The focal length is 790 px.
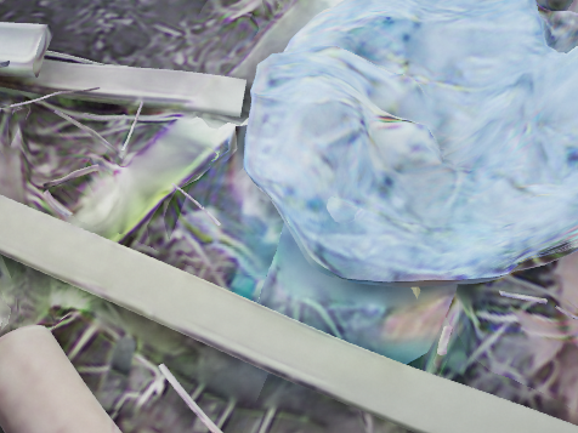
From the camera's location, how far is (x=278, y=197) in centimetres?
36.3

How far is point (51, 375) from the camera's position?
0.33m

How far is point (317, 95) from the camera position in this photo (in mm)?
372

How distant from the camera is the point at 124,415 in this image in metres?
0.35

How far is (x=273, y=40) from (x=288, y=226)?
143 millimetres

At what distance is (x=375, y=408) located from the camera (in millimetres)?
339

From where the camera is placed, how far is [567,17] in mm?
429

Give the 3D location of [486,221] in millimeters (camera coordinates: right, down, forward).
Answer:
(90, 2, 359)

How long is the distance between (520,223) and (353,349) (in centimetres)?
9.3

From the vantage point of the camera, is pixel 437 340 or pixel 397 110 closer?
pixel 437 340

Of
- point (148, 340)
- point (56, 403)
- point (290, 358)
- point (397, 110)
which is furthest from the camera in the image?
point (397, 110)

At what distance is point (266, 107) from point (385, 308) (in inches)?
4.36

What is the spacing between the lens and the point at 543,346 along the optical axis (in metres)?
0.37

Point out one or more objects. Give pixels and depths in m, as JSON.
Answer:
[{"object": "long flat strip", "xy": [115, 271], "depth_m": 0.372}, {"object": "light blue plastic bag", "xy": [459, 72], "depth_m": 0.413}, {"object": "thin pale strand", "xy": [202, 417], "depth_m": 0.348}]

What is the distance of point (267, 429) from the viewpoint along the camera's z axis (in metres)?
0.35

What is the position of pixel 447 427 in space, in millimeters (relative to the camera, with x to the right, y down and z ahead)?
(67, 90, 333)

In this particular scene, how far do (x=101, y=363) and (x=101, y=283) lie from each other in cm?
3.7
